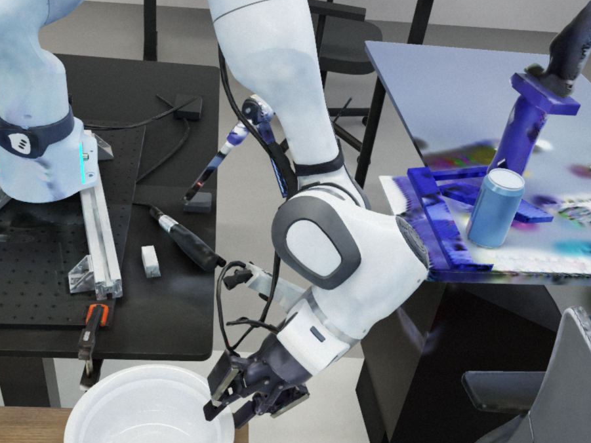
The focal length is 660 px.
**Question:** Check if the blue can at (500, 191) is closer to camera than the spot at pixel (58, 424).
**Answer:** No.

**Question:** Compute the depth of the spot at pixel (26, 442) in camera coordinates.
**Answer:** 87.0 cm.

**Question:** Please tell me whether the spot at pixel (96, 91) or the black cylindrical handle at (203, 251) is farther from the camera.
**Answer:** The spot at pixel (96, 91).

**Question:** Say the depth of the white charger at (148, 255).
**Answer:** 110.1 cm.

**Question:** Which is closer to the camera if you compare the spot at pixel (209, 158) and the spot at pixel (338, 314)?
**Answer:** The spot at pixel (338, 314).

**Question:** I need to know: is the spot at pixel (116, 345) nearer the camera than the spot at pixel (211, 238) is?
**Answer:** Yes.

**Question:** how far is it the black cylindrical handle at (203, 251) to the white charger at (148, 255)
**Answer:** 9.1 cm.

